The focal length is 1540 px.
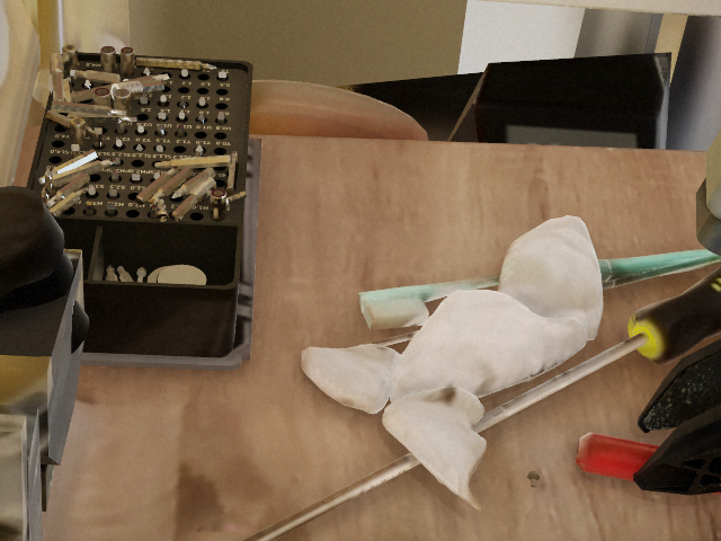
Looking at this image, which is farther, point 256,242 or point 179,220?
point 256,242

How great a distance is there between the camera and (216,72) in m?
0.690

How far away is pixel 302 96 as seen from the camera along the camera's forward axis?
854 millimetres

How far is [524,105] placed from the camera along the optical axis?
838 mm

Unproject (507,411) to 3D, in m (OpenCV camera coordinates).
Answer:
(0.056, 0.054, 0.583)

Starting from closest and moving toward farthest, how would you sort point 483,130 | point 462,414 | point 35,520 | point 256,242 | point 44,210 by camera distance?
point 35,520 → point 44,210 → point 462,414 → point 256,242 → point 483,130

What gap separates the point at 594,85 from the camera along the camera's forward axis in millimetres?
839

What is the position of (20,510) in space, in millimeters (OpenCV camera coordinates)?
(-94, 67, 428)

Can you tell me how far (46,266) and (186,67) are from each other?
224 mm

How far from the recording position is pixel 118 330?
588mm

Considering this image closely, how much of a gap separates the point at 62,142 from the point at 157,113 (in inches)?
1.76

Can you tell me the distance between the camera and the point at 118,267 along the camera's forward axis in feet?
2.017

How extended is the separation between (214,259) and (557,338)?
139mm

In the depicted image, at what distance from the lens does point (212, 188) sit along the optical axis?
615 millimetres

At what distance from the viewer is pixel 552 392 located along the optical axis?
594 mm

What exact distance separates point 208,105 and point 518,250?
0.149 metres

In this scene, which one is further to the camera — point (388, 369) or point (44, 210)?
point (388, 369)

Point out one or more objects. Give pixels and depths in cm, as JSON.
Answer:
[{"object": "white crumpled tissue", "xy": [446, 414], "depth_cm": 56.2}, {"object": "green toothbrush", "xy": [403, 312], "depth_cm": 62.7}]
